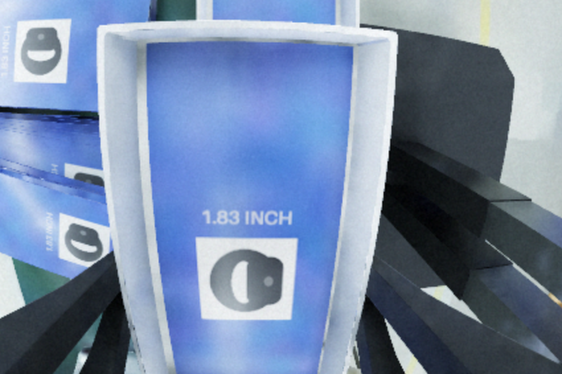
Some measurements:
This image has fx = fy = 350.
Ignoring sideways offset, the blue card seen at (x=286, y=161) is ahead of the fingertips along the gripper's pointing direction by thirteen millimetres.
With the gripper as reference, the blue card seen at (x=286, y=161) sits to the right.
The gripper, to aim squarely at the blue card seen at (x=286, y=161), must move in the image up.
